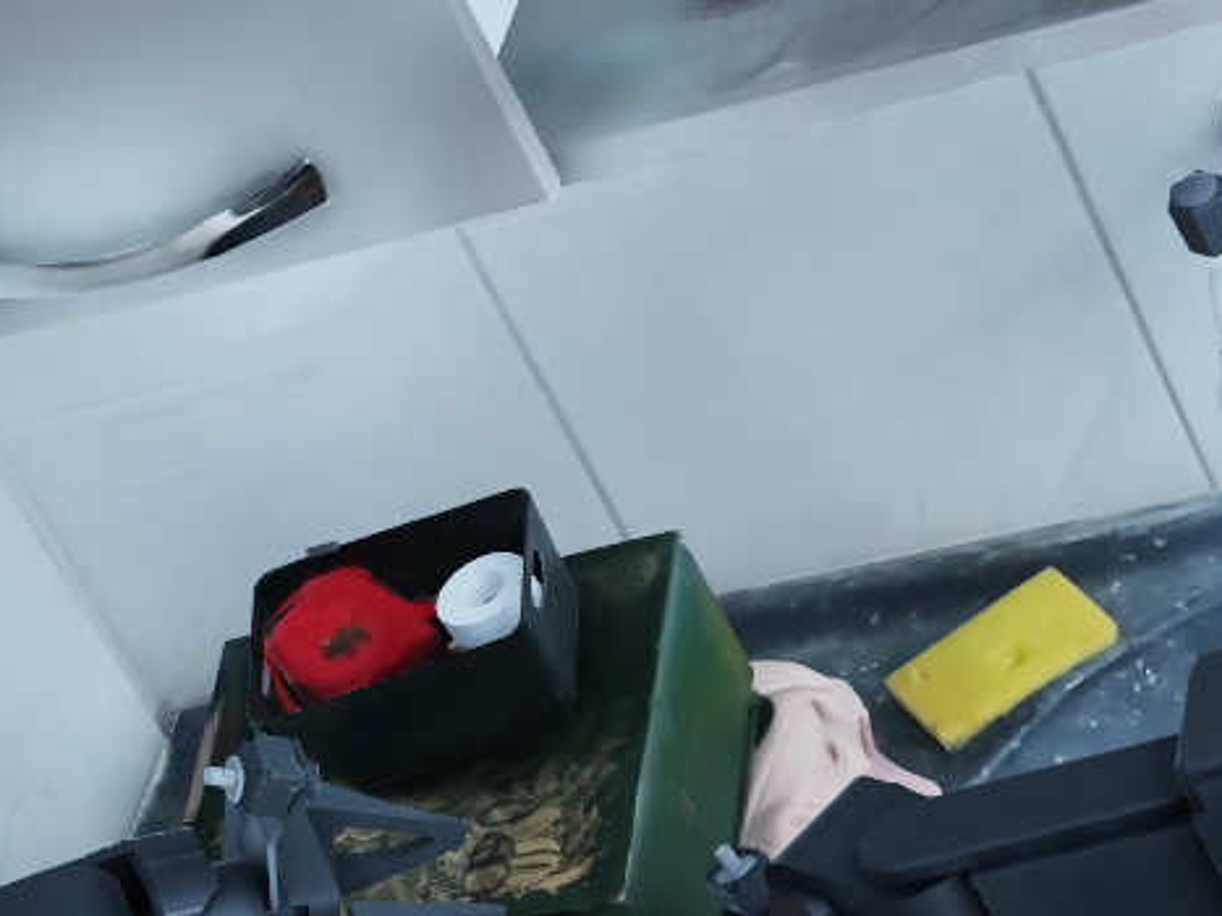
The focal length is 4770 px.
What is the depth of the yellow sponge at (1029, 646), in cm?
253.2
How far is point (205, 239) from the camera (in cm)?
212.8
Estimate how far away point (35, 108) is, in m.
2.137
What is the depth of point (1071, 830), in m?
1.947
